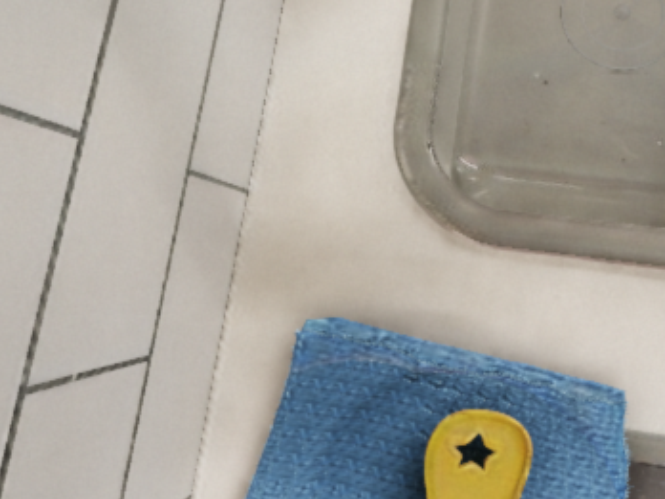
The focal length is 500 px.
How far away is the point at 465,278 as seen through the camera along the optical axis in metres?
0.158

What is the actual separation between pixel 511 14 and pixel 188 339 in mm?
197

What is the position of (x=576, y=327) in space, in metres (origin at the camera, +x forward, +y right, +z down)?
(0.148, 0.079, 0.025)

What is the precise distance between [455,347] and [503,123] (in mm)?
116

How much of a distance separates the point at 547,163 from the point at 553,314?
91 millimetres

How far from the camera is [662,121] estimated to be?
19.7cm

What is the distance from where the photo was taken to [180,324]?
0.157 m

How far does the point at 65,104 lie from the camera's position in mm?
106

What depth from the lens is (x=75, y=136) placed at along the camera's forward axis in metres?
0.109

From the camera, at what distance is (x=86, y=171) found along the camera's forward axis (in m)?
0.114

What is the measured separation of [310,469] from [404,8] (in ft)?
0.504

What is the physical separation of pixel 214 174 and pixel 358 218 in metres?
0.046

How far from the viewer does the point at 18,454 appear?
113mm

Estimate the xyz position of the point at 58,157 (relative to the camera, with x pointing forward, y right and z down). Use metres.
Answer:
(0.107, -0.049, -0.018)

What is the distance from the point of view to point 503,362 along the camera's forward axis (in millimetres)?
148

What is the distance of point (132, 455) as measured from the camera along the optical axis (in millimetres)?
148

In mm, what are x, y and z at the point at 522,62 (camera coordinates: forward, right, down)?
(216, 92, -90)

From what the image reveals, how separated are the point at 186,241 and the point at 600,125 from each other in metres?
0.180
